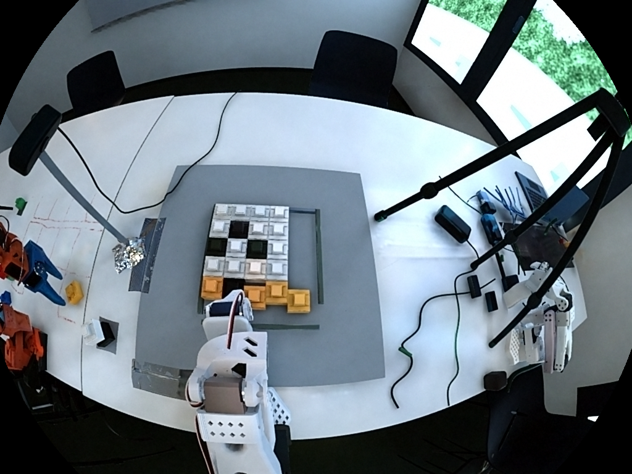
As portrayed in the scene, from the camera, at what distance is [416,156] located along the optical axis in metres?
0.553

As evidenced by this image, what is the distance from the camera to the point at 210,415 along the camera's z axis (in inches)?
5.00

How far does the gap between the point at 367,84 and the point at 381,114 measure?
714mm

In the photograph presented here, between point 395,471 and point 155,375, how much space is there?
51.28 inches

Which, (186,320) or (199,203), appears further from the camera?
(199,203)

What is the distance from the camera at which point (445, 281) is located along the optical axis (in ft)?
1.311

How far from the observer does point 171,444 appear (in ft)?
2.061

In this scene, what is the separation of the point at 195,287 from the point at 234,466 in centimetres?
26.2

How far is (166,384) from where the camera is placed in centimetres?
24.7

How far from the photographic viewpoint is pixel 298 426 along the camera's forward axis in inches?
10.09

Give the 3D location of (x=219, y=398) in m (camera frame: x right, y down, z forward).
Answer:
(-0.074, 0.124, 0.136)

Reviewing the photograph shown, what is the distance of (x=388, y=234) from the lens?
425 millimetres

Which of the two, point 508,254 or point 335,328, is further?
point 508,254

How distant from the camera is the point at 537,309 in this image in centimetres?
30.9

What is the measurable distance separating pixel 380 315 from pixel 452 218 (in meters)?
0.263

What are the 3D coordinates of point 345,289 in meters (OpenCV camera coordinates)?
(0.048, 0.084, 0.360)

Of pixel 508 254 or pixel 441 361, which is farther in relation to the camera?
pixel 508 254
